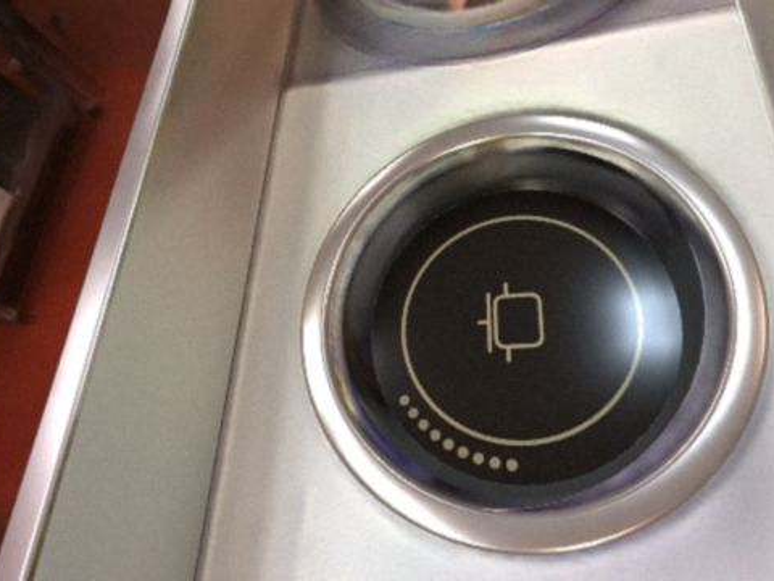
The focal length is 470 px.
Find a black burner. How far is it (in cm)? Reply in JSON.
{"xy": [531, 336], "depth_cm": 27.7}
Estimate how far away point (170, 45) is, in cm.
25.0
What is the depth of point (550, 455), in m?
0.251
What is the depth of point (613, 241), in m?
0.287
